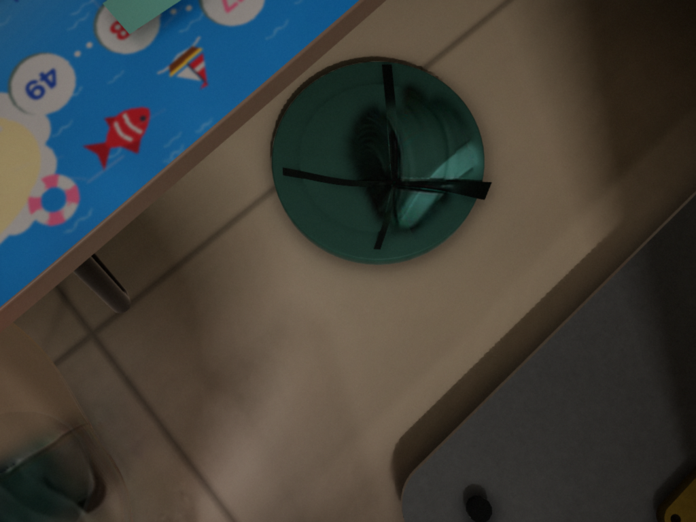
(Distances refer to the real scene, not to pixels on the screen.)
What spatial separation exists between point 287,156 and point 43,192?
0.31 meters

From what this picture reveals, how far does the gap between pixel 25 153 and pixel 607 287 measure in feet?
1.27

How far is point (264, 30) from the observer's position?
20.3 centimetres

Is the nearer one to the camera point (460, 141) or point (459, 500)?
point (459, 500)

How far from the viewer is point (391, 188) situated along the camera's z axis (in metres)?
0.48

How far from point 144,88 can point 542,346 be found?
0.34m

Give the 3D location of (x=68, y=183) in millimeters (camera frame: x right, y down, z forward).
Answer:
(-86, -24, 193)

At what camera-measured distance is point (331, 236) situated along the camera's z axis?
1.571 ft

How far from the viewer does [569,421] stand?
0.43 meters

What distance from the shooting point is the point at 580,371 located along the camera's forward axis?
43.8 centimetres

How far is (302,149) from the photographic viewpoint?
493 mm

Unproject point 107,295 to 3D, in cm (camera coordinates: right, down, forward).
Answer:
(-15.9, 2.3, 41.3)

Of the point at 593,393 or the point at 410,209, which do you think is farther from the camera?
the point at 410,209

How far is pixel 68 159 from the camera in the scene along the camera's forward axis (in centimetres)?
19.5

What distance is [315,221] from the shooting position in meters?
0.48

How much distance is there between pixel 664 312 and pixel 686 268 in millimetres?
37

